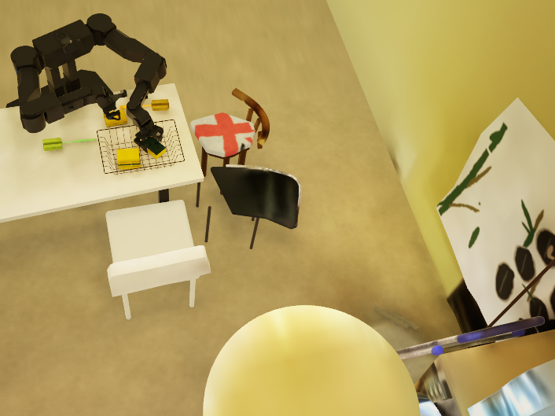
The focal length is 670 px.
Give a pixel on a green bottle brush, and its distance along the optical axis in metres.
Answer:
(49, 141), 3.123 metres

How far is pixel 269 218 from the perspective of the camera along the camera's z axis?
3.520 metres

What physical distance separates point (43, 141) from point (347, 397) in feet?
6.256

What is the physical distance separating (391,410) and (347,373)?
0.168 m

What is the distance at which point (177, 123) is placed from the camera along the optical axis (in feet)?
10.972

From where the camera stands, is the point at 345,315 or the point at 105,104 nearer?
the point at 345,315

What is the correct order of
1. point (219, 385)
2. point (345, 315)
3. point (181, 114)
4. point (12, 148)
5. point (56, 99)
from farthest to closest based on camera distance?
point (181, 114), point (12, 148), point (56, 99), point (345, 315), point (219, 385)

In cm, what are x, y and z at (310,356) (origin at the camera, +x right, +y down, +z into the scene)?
(10.3, 46.0, 208.5)

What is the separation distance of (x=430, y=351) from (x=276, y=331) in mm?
1055

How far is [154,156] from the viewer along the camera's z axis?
10.511 ft

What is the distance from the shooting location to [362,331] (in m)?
2.150

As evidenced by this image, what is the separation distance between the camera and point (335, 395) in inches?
80.00

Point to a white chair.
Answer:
(152, 238)

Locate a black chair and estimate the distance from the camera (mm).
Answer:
[272,197], 3584 mm

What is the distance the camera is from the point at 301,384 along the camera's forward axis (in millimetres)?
2035

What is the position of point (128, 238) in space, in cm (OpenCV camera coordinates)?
(-73.3, 15.1, 329.9)

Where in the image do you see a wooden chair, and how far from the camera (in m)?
[254, 104], 3.667 m

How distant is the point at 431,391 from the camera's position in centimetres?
276.1

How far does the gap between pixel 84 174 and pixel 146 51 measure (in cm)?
65.3

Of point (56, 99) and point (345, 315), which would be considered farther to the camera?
point (56, 99)

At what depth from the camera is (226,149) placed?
3.604m
